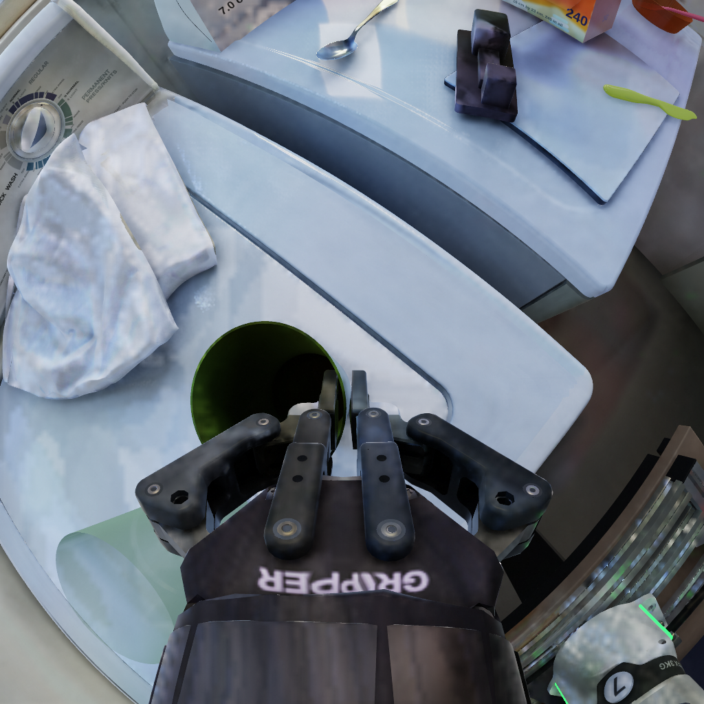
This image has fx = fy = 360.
Query: If I'm looking through this camera, how far away is the white cloth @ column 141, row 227 in m? Number only.
Result: 0.257
Query: Based on this wrist cam shot, is the white cloth left of where the TCP is now? Answer yes or no.
Result: yes
Query: Check the wrist cam and decide if the hand goes up or down to aim at the dark blocky holder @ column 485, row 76.
Result: up
